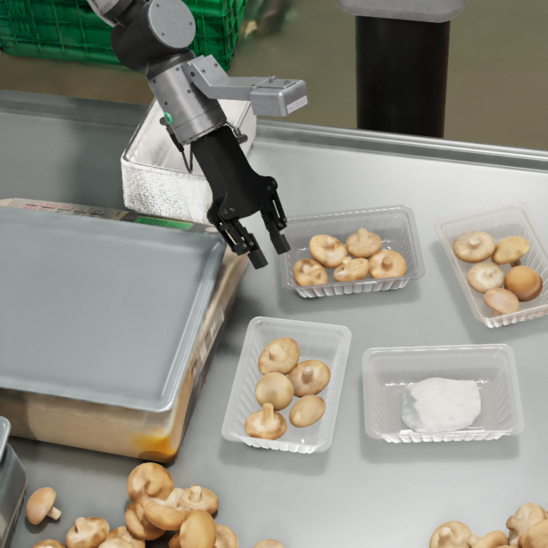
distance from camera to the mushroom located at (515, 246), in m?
1.45
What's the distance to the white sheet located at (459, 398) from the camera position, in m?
1.35
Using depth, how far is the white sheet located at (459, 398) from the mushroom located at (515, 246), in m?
0.21
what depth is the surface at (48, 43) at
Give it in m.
2.94
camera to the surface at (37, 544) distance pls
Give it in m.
1.26
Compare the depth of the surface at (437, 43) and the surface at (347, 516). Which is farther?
surface at (437, 43)
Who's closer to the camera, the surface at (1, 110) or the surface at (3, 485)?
surface at (3, 485)
